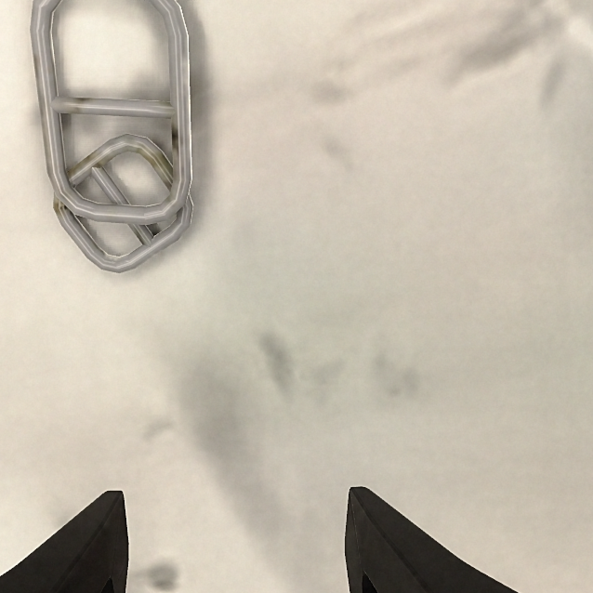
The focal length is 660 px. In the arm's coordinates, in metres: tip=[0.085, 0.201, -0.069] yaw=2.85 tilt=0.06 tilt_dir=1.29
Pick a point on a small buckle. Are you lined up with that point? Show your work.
Small buckle: pixel (55, 151)
Spot straight below the gripper: (235, 424)
Error right in the picture ≈ -0.029 m
Error up in the picture ≈ 0.057 m
Picture right, in the arm's axes = (cos(yaw), sin(yaw)) = (cos(2.85), sin(2.85)) = (-0.958, 0.287)
Picture up, in the arm's axes = (-sin(yaw), cos(yaw)) = (-0.287, -0.958)
Move = error right * picture right + error up * picture up = -0.029 * (-0.958, 0.287) + 0.057 * (-0.287, -0.958) = (0.011, -0.063) m
Goal = tip + move = (0.085, 0.201) + (0.011, -0.063) = (0.096, 0.138) m
Distance to move = sqrt(0.011^2 + (-0.063)^2) = 0.064 m
Lined up (within 0.02 m)? 0.064 >= 0.02, so no
